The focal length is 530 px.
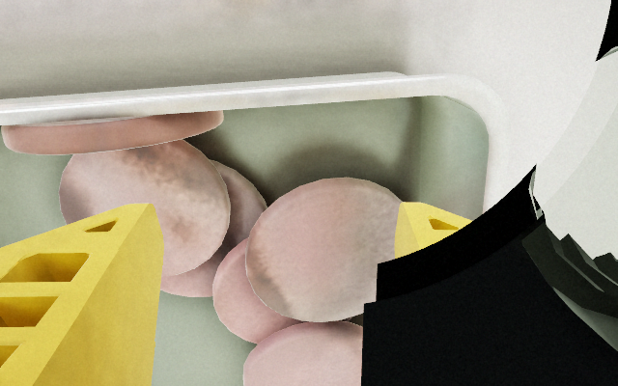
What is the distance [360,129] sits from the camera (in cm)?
18.3

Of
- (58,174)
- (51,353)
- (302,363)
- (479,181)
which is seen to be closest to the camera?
(51,353)

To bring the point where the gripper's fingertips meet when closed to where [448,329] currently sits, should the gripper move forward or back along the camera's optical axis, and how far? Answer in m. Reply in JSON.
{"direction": "back", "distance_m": 0.093}

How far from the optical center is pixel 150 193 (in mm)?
177

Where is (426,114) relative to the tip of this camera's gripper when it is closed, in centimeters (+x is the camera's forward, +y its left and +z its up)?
(5.8, -4.4, 3.0)

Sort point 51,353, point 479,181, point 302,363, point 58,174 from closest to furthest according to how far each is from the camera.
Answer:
1. point 51,353
2. point 479,181
3. point 58,174
4. point 302,363

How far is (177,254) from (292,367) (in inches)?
2.75

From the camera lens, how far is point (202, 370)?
9.55 inches

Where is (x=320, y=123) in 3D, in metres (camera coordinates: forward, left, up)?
(0.182, -0.004, 0.024)

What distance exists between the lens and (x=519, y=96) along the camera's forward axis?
0.179 meters

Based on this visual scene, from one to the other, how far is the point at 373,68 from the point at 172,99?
7.7cm

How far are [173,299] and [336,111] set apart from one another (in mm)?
107

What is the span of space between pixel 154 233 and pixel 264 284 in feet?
0.277

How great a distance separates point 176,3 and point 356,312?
12.7 centimetres

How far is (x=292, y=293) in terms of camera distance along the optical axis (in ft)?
0.632

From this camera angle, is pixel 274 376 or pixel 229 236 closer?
pixel 229 236

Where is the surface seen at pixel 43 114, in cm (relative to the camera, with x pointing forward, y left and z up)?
(12.2, 6.2, 1.8)

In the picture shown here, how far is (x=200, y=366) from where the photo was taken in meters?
0.241

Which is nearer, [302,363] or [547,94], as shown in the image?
[547,94]

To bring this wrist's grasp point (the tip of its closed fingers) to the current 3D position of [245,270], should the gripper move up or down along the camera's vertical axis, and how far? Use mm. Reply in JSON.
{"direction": "down", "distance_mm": 24}

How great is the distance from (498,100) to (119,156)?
0.116 metres

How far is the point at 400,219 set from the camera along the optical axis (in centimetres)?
10.8

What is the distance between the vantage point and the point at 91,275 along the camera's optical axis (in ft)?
0.261

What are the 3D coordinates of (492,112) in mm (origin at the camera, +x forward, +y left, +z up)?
(123, -43, 19)

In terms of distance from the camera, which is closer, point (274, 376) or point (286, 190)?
point (286, 190)

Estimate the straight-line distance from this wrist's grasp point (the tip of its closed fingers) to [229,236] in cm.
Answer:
8.8

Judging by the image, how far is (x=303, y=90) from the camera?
0.120 meters
